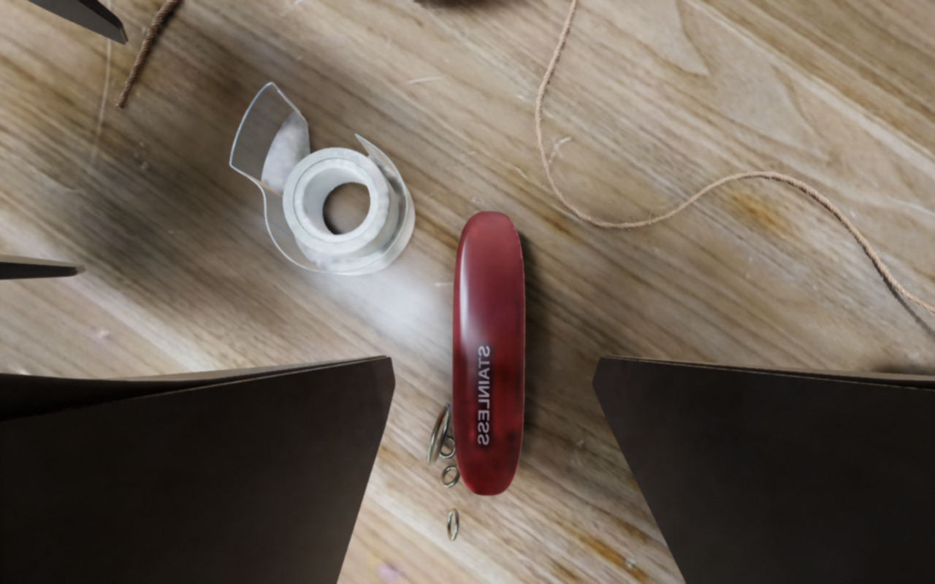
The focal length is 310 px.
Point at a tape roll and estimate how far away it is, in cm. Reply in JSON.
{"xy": [262, 150], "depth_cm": 14.5}
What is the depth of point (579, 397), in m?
0.150
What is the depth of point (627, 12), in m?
0.150
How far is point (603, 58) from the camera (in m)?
0.150
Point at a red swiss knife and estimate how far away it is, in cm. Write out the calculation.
Location: (484, 298)
Edge pixels: (468, 488), (508, 217)
Size in pixels = √((508 - 468)² + (488 - 217)²) = 274 px
Real size ≈ 10.5 cm
Depth = focal length · real size / size in pixels = 310 · 10.5 / 274 = 11.9 cm
